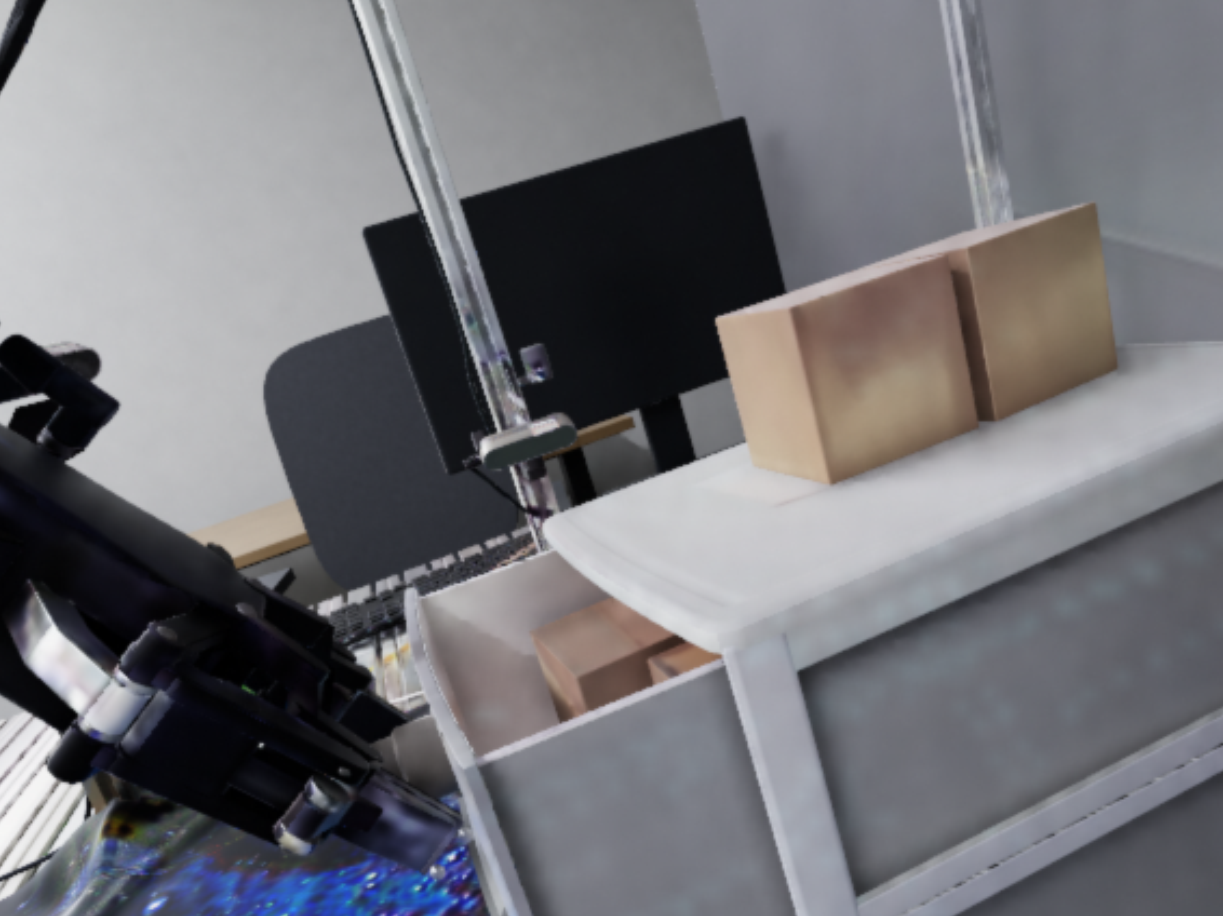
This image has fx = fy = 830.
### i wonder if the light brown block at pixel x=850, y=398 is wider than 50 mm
Yes.

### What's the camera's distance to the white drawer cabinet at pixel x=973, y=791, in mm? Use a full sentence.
Relative to the camera, the white drawer cabinet at pixel x=973, y=791 sits at a depth of 234 mm.

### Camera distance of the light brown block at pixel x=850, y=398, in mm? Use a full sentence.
The camera is separated from the light brown block at pixel x=850, y=398 by 269 mm.

